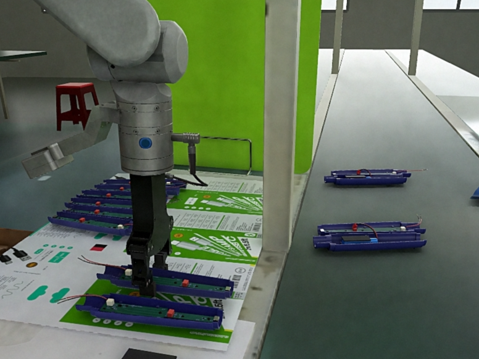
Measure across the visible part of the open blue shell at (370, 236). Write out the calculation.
Real span ≈ 16.8 cm
Endpoints: (312, 238), (420, 235)
Span in pixels = √((420 - 312)² + (238 - 235)²) = 108 px
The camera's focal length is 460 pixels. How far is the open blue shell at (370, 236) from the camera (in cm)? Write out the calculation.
Depth = focal length · real span / span in pixels = 460 · 16.8 / 108 = 71.6 cm
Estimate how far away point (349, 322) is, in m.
0.540
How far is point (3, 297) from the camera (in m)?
0.578
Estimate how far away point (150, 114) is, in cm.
46.1
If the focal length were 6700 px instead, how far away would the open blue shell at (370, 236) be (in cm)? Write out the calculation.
Depth = focal length · real span / span in pixels = 6700 · 16.8 / 108 = 1042.2 cm
